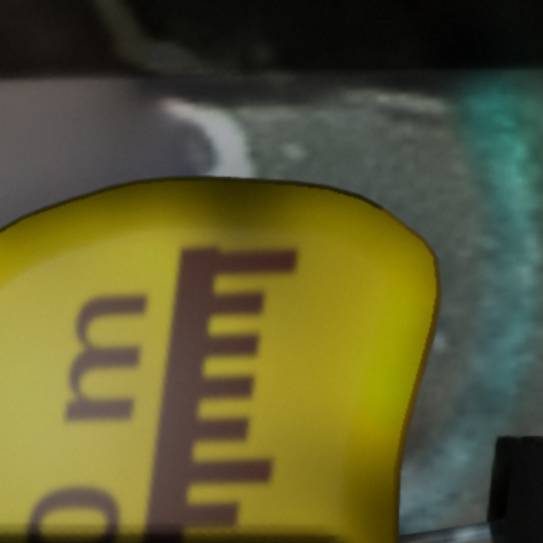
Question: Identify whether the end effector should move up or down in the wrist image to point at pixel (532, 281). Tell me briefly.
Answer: For the jaws to point directly at pixel (532, 281), the camera frame direction is up.

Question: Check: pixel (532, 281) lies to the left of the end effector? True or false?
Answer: False.

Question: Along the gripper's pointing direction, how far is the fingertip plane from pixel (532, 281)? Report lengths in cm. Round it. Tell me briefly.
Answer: The approach depth from the fingertips to pixel (532, 281) is about 3 cm.

